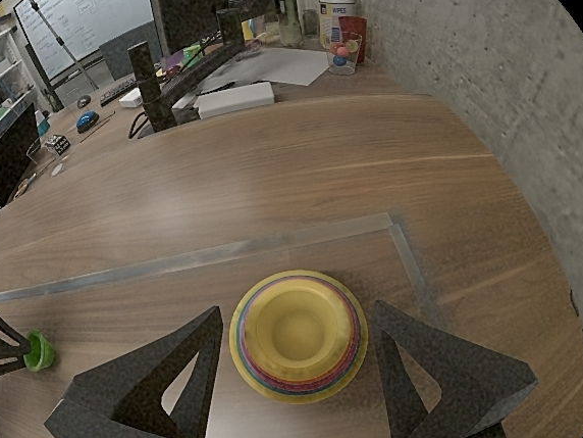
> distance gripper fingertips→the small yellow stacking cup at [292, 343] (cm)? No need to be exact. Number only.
4
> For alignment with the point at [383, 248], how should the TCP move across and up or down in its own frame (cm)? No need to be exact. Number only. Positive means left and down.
(-8, 2)
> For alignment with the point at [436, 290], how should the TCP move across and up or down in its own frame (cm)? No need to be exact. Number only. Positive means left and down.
(-13, 4)
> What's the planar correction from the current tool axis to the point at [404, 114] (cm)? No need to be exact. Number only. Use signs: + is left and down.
(-18, -12)
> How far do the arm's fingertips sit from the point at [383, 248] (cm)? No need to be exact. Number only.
14
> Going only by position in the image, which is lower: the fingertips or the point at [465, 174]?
the fingertips
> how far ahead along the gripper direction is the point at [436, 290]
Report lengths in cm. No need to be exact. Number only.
7
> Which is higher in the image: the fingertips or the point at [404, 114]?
the point at [404, 114]
